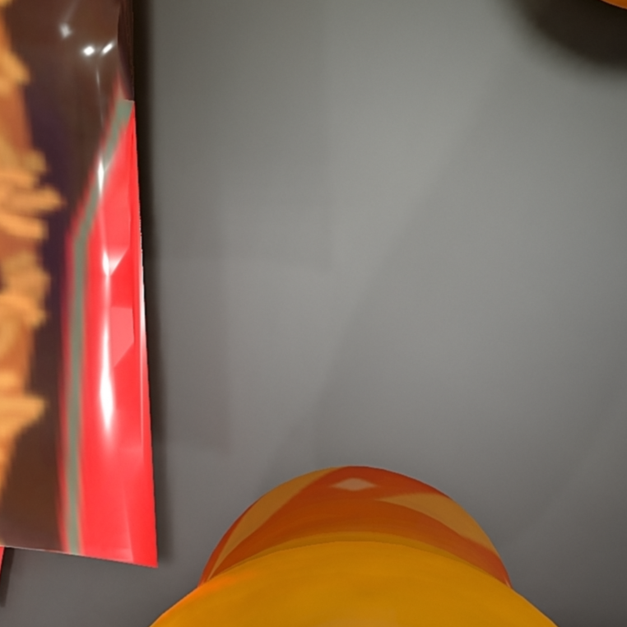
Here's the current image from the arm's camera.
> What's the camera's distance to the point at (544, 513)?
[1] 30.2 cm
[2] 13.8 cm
[1]
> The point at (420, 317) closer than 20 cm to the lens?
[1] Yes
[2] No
[2]
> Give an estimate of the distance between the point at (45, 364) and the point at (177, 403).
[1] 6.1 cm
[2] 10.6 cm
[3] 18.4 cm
[1]
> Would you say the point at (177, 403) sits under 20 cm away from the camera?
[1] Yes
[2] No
[2]
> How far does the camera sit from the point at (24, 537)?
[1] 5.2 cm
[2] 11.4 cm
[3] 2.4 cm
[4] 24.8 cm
[4]
